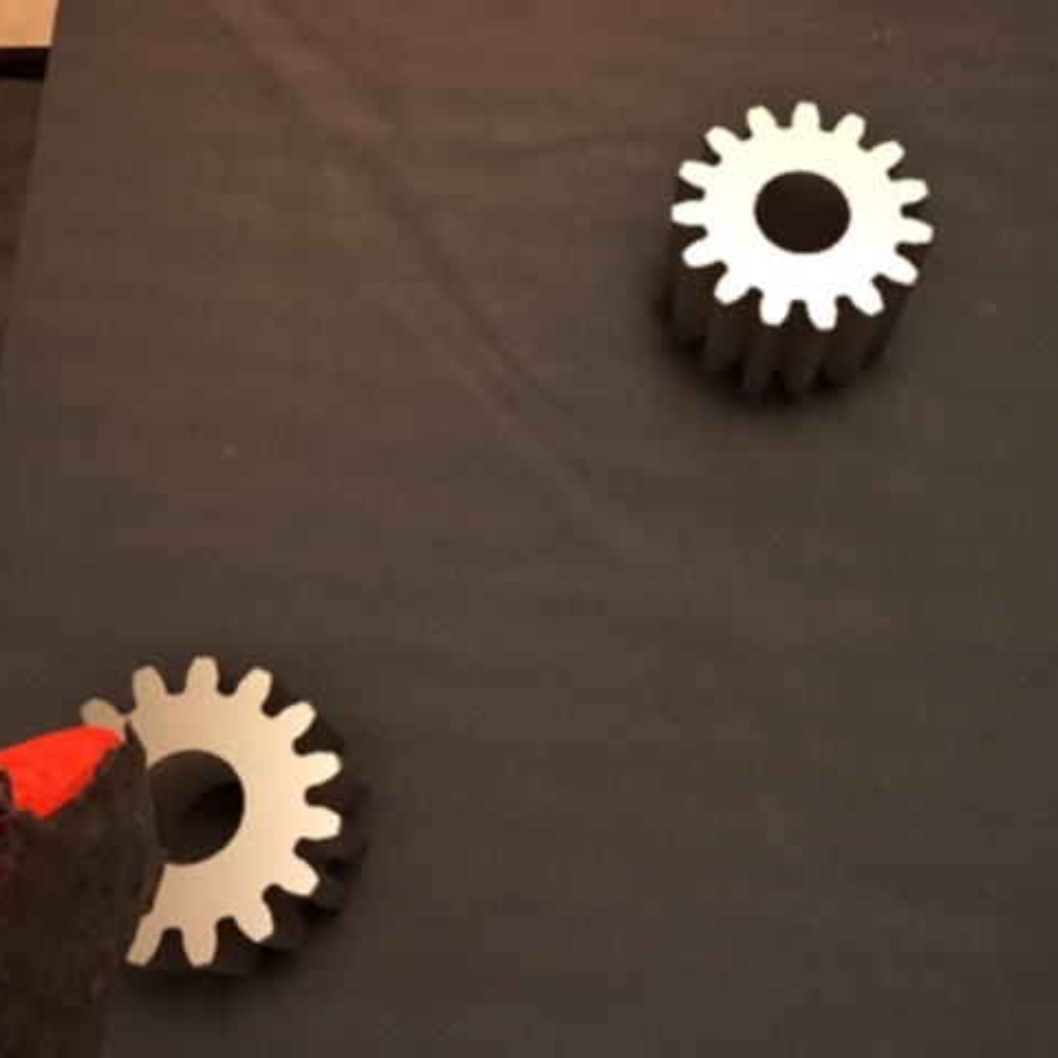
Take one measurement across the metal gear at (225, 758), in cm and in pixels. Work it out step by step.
Real size ≈ 4.0 cm
Endpoints: (206, 654), (260, 943)
Size in pixels = sqrt((260 - 206)^2 + (943 - 654)^2) = 294 px
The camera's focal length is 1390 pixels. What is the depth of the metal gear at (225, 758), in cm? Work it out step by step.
Depth = focal length * real size / size in pixels = 1390 * 4.0 / 294 = 18.9 cm
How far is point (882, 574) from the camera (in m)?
0.23
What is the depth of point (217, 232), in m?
0.25
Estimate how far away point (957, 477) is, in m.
0.24
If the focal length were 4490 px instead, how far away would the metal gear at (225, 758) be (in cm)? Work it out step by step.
Depth = focal length * real size / size in pixels = 4490 * 4.0 / 294 = 61.1 cm
